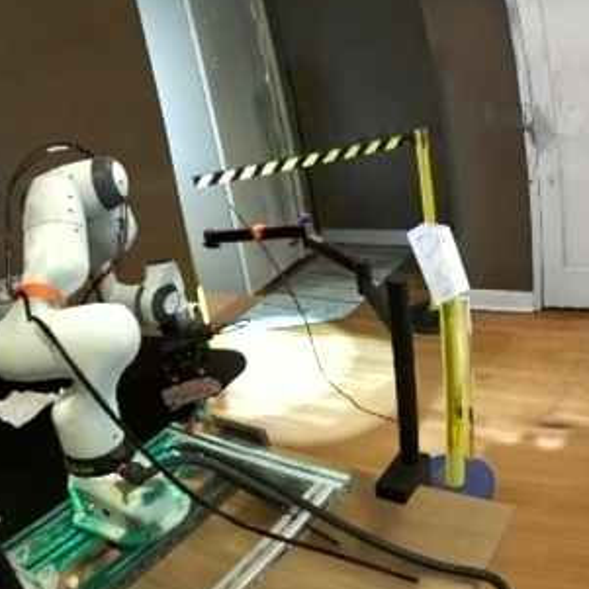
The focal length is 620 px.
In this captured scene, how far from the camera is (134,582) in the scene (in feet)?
3.07

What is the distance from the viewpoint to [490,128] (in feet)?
9.16

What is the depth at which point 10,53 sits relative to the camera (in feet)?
5.84

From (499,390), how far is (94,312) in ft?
6.66

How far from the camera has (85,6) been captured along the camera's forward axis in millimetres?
2023

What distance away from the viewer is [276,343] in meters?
3.28

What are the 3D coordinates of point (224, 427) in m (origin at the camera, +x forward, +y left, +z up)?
(1.298, 0.142, -0.283)

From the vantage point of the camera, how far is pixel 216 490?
1089 millimetres

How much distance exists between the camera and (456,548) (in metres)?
0.92

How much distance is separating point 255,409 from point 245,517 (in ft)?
5.49

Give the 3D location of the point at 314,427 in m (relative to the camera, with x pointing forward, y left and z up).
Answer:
(2.547, -0.091, -0.549)

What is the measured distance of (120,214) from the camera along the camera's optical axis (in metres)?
1.23

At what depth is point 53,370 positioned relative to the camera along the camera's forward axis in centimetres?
91.6

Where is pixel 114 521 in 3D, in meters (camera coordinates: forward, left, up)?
(0.993, 0.290, -0.397)
